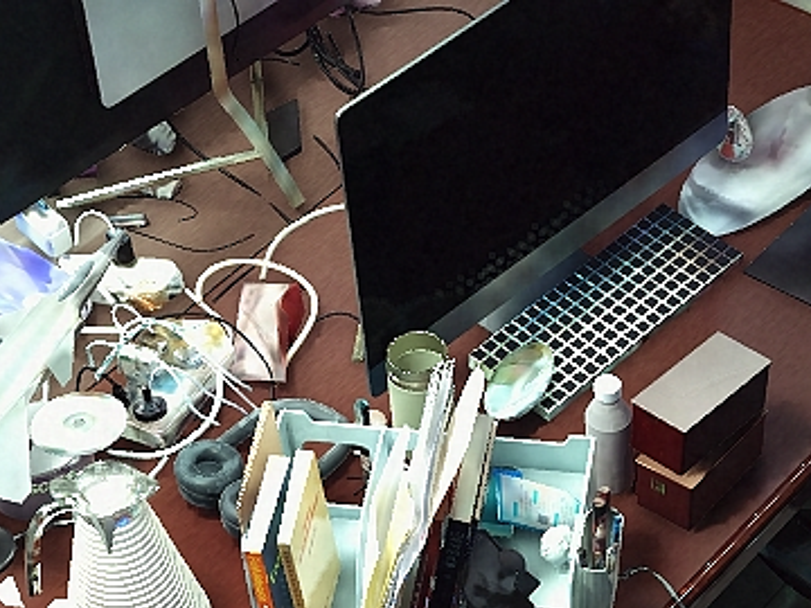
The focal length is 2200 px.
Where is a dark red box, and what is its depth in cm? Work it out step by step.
Pixel: (656, 489)
Opposite edges: (637, 503), (758, 458)
Apparent size = √((758 − 637)² + (503 − 458)²) = 129 px
Real size ≈ 16.0 cm
Distance from the camera = focal length × real size / apparent size = 2200 × 16.0 / 129 = 272.9 cm
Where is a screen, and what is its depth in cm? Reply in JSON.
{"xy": [93, 57], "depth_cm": 277.4}
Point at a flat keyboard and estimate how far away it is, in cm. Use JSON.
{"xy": [568, 318], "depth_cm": 278.5}
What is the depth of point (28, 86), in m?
2.761
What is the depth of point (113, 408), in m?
2.679
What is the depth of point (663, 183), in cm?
286.0
